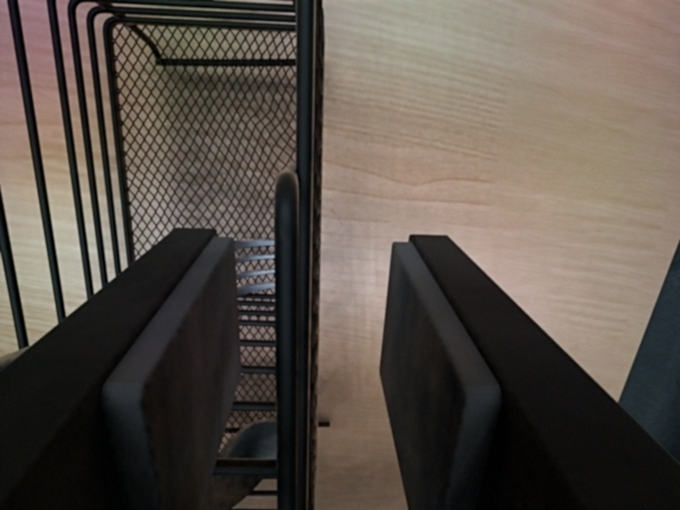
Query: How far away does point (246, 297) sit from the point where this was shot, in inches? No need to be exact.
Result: 7 inches.
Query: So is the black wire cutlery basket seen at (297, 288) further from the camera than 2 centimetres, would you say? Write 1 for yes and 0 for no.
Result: 1
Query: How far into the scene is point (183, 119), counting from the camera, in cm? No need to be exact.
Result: 18 centimetres.
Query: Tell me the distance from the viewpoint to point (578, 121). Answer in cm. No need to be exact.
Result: 19 centimetres.
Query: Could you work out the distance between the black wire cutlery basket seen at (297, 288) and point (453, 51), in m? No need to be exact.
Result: 0.17 metres.
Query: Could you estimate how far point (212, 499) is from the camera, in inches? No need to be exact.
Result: 6 inches.
